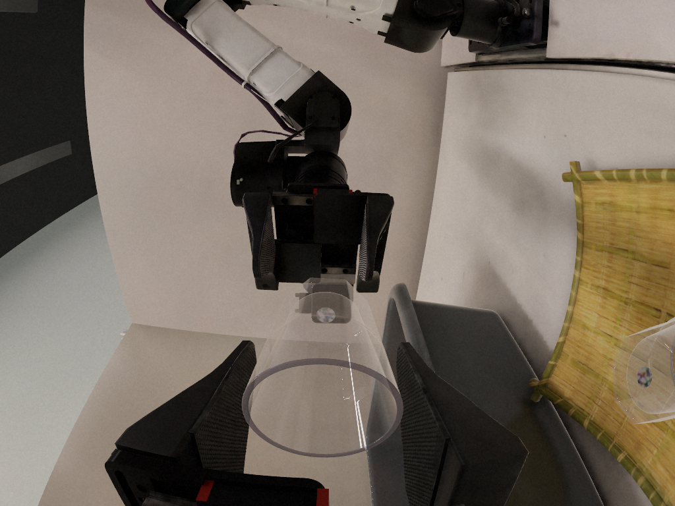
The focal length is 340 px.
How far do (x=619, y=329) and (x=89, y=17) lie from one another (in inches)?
42.65

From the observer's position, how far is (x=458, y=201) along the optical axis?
59.0cm

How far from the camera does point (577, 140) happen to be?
0.261 metres

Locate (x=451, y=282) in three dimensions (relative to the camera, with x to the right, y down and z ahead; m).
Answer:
(0.213, 0.055, 0.619)

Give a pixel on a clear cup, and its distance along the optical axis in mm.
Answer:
(336, 359), 113 mm

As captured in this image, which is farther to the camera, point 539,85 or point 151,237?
point 151,237

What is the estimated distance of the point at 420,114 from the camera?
0.691m

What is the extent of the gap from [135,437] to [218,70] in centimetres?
73.9

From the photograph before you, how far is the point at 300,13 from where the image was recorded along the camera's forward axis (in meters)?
0.585

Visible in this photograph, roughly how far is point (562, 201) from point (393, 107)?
0.481 m

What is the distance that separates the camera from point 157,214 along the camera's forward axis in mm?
782

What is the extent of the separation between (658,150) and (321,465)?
2.423 feet

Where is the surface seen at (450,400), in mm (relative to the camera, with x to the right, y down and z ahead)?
(37, 48, 100)

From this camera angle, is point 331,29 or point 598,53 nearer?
point 598,53

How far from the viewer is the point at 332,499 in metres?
0.551

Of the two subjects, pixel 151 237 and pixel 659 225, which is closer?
pixel 659 225

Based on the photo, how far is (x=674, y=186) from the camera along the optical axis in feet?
0.477

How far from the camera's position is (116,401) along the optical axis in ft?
2.244
